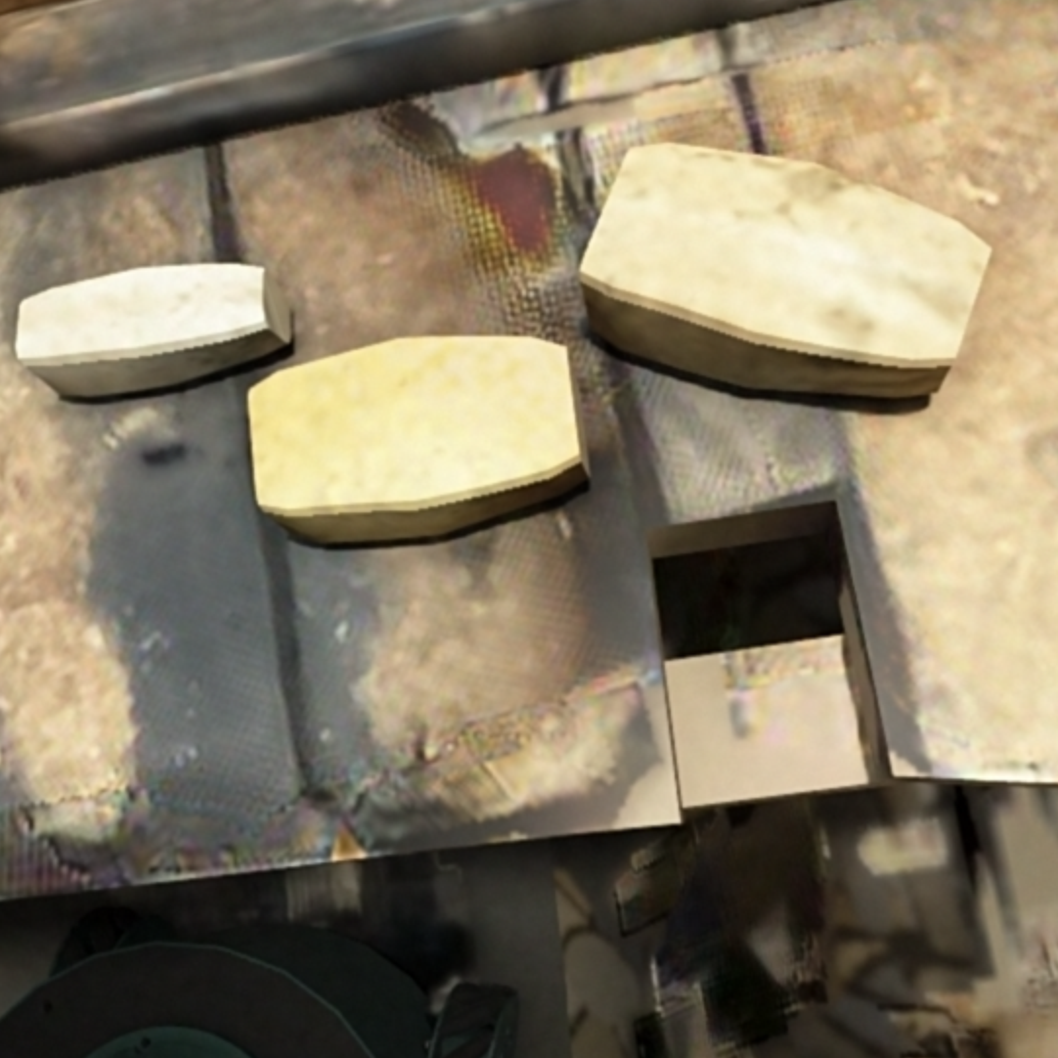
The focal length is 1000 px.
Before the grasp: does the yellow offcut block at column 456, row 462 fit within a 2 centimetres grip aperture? No.
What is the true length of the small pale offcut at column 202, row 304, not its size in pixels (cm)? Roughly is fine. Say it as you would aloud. Seven centimetres.
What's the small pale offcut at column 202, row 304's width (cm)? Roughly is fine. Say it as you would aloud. Three centimetres.
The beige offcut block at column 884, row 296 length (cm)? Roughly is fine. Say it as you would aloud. Eight centimetres.
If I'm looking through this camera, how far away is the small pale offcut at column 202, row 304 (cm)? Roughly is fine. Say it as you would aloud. Twenty-four centimetres.
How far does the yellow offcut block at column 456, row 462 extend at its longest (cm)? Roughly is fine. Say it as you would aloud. Seven centimetres.
